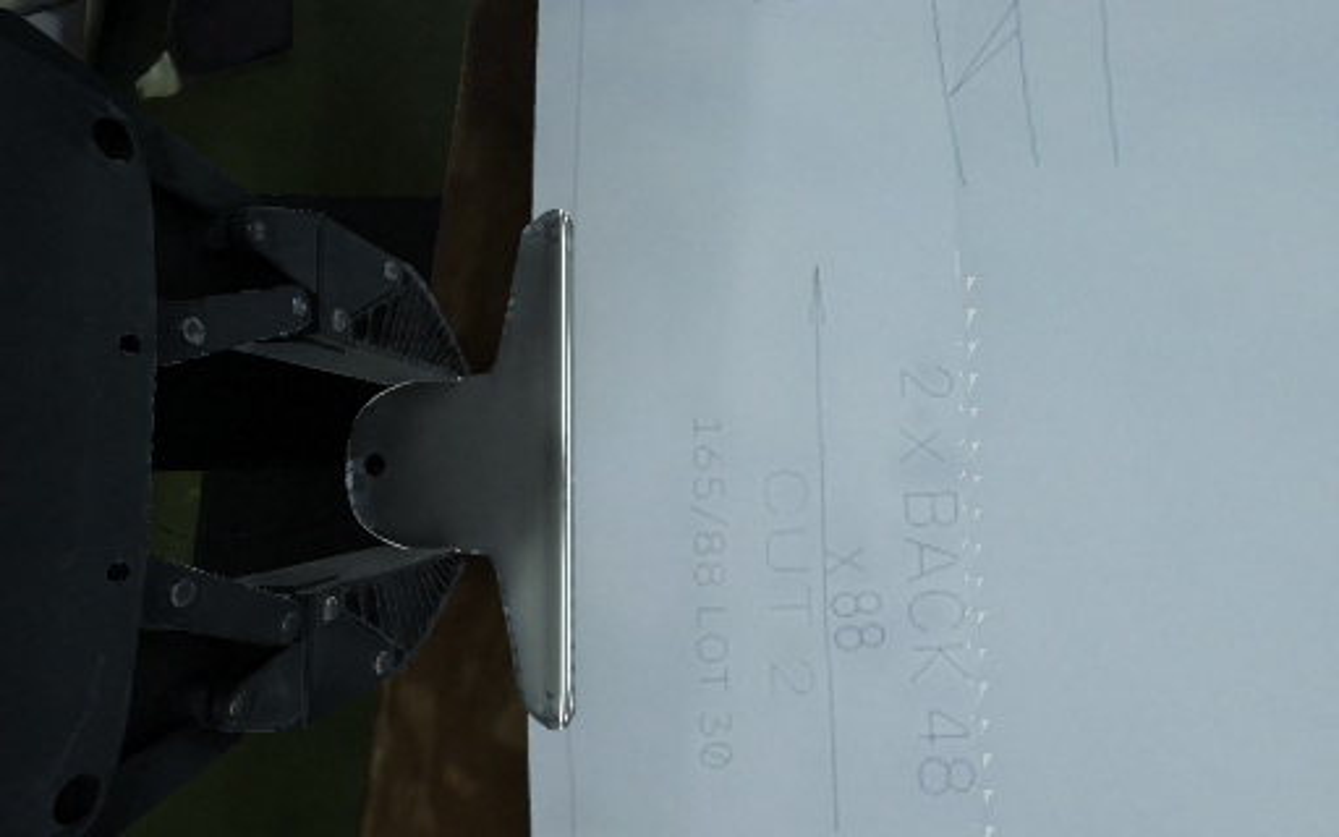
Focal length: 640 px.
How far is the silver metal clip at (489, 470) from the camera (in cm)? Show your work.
Actual span ≈ 6.4 cm
Edges: (348, 470), (574, 470)
Span in the image = 574 - 348 = 226 px
Depth = focal length × actual span / span in the image = 640 × 6.4 / 226 = 18.1 cm
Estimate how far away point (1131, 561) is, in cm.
18.3
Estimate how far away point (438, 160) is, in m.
1.110
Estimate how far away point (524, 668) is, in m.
0.175
